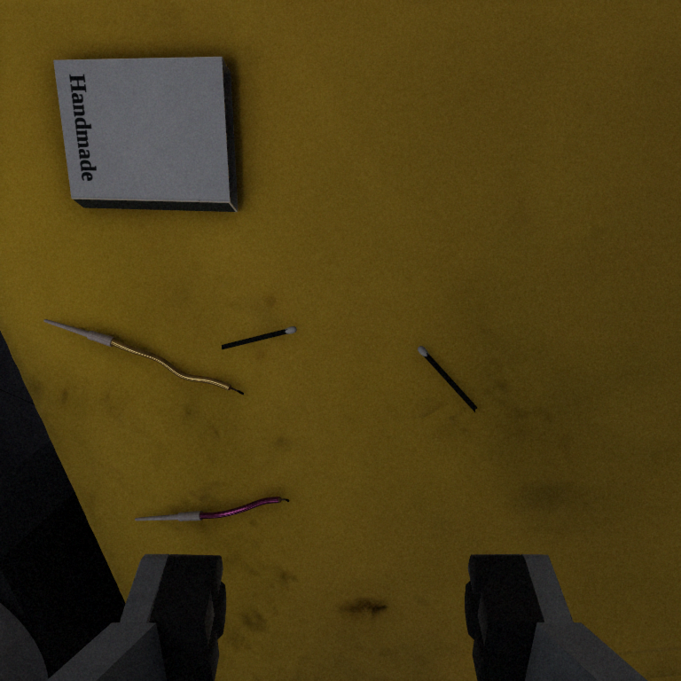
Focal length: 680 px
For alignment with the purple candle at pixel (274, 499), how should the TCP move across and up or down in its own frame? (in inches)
1.5 inches to the left; 6.2 inches down
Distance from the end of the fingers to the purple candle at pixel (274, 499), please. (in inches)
10.0 inches
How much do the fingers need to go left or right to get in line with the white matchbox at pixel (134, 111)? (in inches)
3.9 inches to the left
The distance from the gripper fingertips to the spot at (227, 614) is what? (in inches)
12.7 inches
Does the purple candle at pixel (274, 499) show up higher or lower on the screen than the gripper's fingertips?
higher
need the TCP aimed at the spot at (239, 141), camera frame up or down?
up
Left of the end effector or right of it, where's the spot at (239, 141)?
left
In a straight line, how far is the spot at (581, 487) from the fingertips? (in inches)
9.7 inches
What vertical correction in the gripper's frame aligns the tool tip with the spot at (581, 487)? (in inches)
5.0 inches down
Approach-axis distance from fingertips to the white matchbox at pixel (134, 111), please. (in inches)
9.3 inches
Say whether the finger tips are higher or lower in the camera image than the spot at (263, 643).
higher
